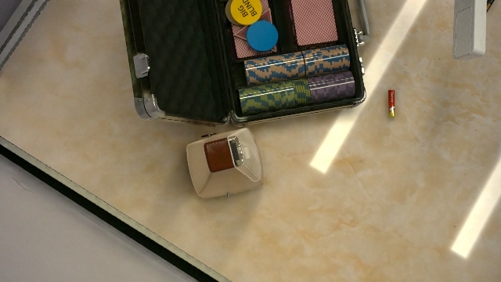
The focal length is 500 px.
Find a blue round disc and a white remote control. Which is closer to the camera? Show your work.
Blue round disc: pixel (259, 35), depth ≈ 77.4 cm
White remote control: pixel (477, 51), depth ≈ 59.9 cm
Depths: 59.9 < 77.4
Closer to the camera: white remote control
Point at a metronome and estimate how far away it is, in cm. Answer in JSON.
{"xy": [204, 168], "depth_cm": 61.6}
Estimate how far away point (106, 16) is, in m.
0.801
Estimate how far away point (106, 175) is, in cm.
77.6
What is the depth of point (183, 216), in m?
0.772
